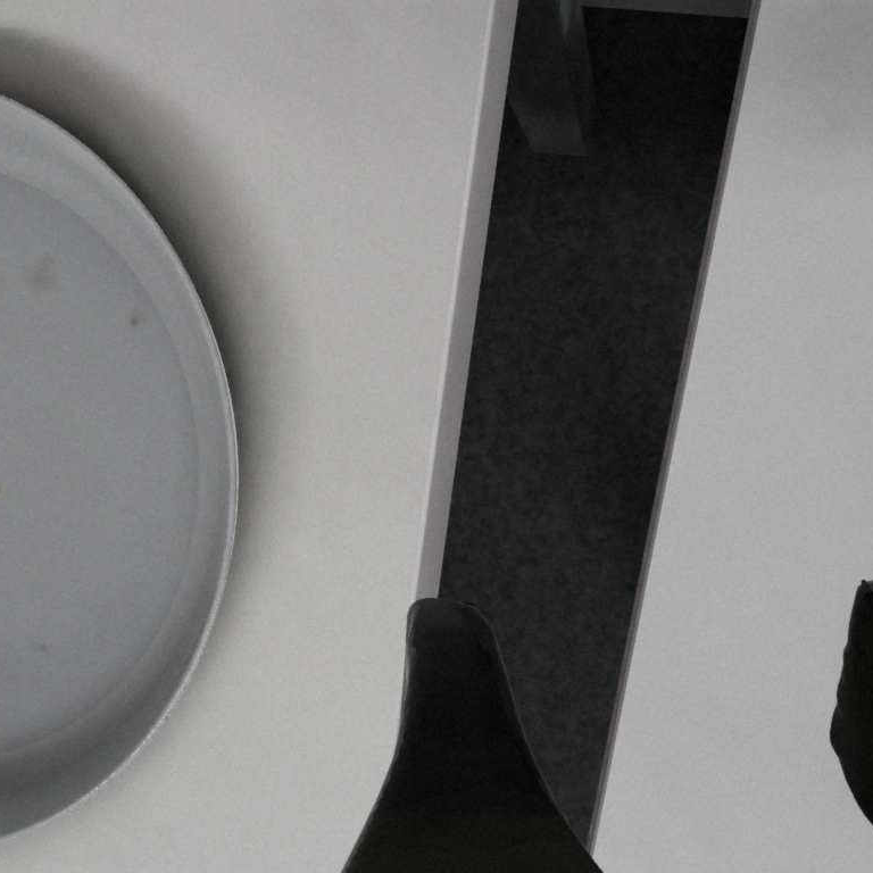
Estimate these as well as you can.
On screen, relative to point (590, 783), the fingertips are higher.
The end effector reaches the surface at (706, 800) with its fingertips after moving 1.9 inches right, 3.4 inches down and 2.9 inches forward.
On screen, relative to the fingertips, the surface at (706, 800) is lower.
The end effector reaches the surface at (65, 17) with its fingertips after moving 3.5 inches left, 2.6 inches up and 7.0 inches forward.
